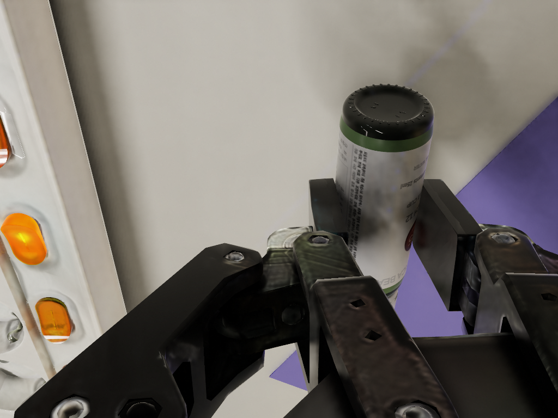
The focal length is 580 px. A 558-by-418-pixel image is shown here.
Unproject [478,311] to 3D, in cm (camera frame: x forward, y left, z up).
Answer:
(12.3, -4.2, -2.2)

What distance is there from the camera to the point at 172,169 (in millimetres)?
222

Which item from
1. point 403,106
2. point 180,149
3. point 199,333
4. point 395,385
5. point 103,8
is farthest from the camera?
point 180,149

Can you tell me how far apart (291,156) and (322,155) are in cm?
1.2

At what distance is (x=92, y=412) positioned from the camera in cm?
8.1

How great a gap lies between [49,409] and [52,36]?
129 millimetres

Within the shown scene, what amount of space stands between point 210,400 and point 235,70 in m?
0.117

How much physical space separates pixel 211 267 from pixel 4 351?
0.160 m

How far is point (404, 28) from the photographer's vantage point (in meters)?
0.184

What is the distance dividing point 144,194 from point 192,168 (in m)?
0.024

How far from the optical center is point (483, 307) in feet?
0.389

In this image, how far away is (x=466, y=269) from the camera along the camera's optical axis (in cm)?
13.5

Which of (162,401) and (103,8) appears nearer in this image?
(162,401)

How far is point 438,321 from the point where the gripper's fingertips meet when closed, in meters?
0.124

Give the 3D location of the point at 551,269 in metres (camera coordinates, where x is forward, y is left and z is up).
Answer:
(0.125, -0.059, -0.013)

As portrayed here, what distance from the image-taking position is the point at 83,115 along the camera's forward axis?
0.680ft

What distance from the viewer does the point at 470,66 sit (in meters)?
0.192

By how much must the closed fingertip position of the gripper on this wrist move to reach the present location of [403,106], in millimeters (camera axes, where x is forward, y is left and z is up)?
(-23, -4, 27)

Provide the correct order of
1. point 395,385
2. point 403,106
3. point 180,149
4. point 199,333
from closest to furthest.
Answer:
point 395,385 < point 199,333 < point 403,106 < point 180,149

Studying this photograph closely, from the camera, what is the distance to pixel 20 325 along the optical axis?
0.242 metres

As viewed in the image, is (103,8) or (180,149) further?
(180,149)

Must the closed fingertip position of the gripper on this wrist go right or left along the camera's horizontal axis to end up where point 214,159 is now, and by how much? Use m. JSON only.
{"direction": "left", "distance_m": 0.052}

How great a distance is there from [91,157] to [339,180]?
0.350ft

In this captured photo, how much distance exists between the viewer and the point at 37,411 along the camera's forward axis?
0.267 ft

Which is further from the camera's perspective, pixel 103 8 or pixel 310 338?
pixel 103 8

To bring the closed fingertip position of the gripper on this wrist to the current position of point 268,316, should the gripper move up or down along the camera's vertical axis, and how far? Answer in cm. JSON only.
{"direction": "down", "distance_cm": 2.3}

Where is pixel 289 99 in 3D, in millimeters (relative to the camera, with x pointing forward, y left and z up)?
(201, -3, 38)
